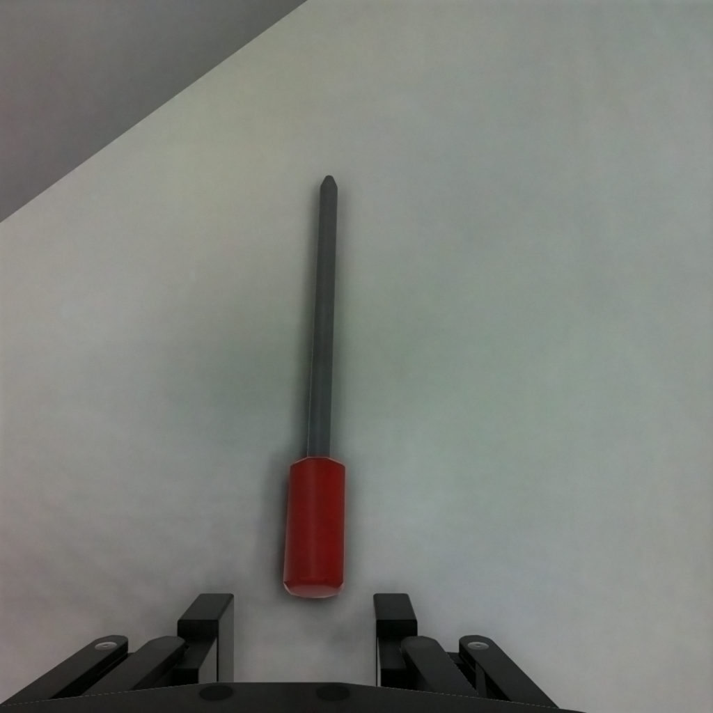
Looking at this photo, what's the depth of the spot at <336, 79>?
26.9cm.

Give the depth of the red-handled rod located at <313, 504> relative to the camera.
17.2cm.

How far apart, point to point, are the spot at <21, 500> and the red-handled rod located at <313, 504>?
7.9cm.

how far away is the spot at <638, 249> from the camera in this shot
22.9cm.

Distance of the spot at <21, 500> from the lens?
18.8cm.

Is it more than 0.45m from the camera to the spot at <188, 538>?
Nope.

